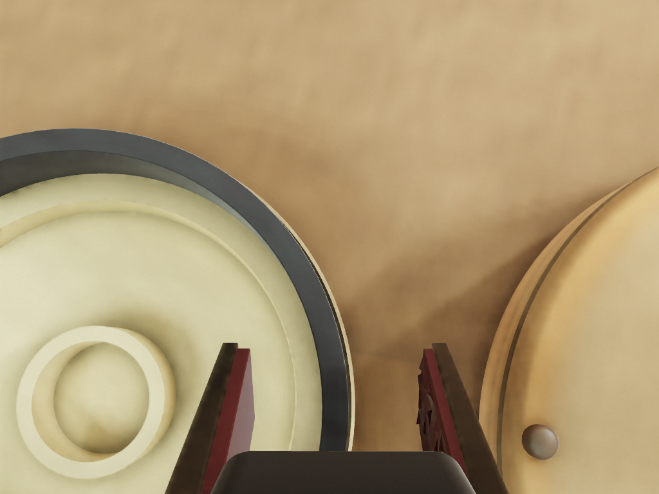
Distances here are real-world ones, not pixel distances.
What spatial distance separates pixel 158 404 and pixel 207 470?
0.078 m

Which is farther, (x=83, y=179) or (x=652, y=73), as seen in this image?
(x=652, y=73)

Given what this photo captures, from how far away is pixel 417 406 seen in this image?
0.194 m

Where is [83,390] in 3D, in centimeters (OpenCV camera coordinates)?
(-7.9, 4.6, 19.0)

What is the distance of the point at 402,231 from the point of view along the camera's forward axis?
0.670 feet

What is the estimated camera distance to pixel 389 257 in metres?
0.203

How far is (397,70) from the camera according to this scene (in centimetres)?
21.5

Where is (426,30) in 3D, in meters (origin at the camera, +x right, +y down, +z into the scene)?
(0.036, -0.079, 0.217)

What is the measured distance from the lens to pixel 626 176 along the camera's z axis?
0.207 meters

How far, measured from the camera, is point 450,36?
21.7 centimetres

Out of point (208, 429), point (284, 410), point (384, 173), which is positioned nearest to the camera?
point (208, 429)

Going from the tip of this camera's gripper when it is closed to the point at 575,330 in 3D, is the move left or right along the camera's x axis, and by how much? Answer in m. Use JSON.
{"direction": "right", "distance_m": 0.061}

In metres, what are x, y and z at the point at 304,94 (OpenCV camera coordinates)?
(-0.009, -0.055, 0.213)

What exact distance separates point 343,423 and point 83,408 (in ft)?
0.297

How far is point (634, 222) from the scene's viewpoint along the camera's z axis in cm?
15.6

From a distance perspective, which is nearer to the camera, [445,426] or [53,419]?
[445,426]

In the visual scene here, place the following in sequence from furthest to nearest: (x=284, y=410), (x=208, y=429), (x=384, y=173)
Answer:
(x=384, y=173) > (x=284, y=410) > (x=208, y=429)

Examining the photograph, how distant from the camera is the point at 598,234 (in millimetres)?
158

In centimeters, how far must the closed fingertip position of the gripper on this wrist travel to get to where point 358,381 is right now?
5.5

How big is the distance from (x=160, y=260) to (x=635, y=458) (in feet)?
0.481

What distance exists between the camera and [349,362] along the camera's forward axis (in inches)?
6.60

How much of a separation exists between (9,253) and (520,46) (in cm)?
19.1

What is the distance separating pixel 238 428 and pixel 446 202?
0.117 metres

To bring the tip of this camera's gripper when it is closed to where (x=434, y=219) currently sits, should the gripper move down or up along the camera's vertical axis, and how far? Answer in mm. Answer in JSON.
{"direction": "up", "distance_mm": 42}

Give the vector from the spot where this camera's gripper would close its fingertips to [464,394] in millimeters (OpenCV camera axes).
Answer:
(26, -3, -21)

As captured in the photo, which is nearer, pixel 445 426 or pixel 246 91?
pixel 445 426

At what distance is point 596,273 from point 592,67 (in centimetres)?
9.8
